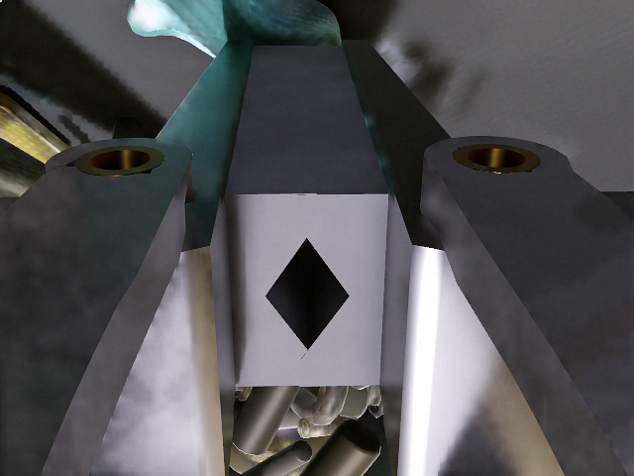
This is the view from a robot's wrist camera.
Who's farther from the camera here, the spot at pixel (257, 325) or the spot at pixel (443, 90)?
the spot at pixel (443, 90)
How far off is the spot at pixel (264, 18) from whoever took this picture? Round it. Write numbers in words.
twelve centimetres
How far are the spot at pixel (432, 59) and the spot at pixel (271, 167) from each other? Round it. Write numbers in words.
eight centimetres
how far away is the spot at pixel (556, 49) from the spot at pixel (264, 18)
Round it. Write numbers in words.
six centimetres
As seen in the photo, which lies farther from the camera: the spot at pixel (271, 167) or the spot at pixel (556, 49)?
the spot at pixel (556, 49)
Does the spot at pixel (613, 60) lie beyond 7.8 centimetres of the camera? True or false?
true
